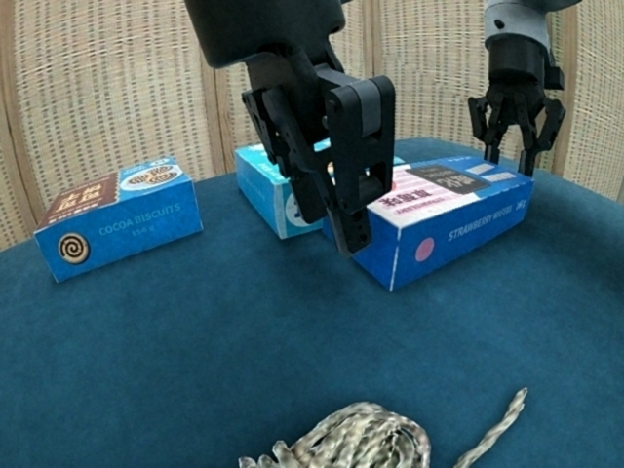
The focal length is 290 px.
Which is the more faraway one, the surface at (395, 164) or the beige rope at (504, 425)?
the surface at (395, 164)
Could you estimate how far the surface at (34, 225) is from the camera, in millimeters?
444 mm
How far does the surface at (85, 63) lie from the point of view of this shot, in millimeters?
401 mm
Need depth of the surface at (59, 56) from the camera. In millimeters, please.
356 mm
What's the range from the camera to the surface at (468, 394), in millimeters?
115 mm
In this picture, how far from the camera is the surface at (136, 30), in millimeters?
434 mm
